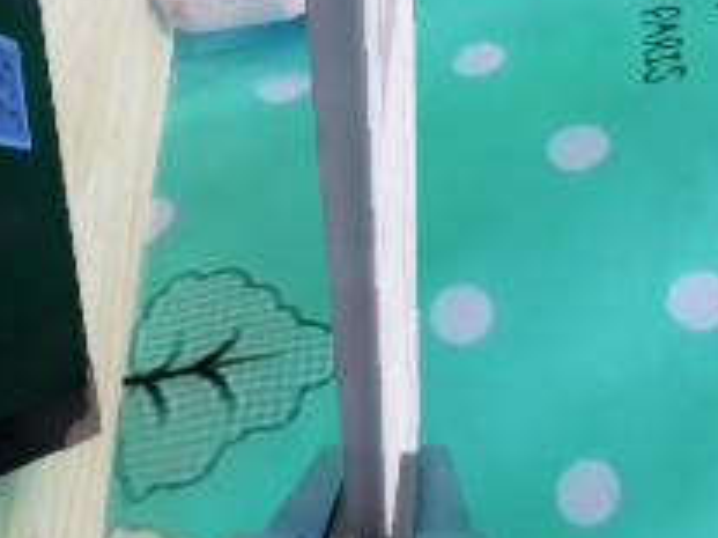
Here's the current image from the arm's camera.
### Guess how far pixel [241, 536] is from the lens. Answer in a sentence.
From where the picture was taken, pixel [241, 536] is about 7.0 cm away.

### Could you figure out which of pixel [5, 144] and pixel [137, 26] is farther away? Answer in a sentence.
Of pixel [5, 144] and pixel [137, 26], the one sitting further away is pixel [137, 26].

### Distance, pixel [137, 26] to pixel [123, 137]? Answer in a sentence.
The real-world distance between pixel [137, 26] and pixel [123, 137] is approximately 6.6 cm.

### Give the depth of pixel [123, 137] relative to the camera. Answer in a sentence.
The picture puts pixel [123, 137] at a depth of 40.5 cm.

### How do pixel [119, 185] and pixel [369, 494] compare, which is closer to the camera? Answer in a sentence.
Weighing pixel [119, 185] against pixel [369, 494] for camera distance, the nearer is pixel [369, 494].

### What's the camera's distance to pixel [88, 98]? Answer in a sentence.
Pixel [88, 98] sits 37.6 cm from the camera.

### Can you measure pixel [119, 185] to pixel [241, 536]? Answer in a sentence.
The real-world distance between pixel [119, 185] and pixel [241, 536] is approximately 34.4 cm.

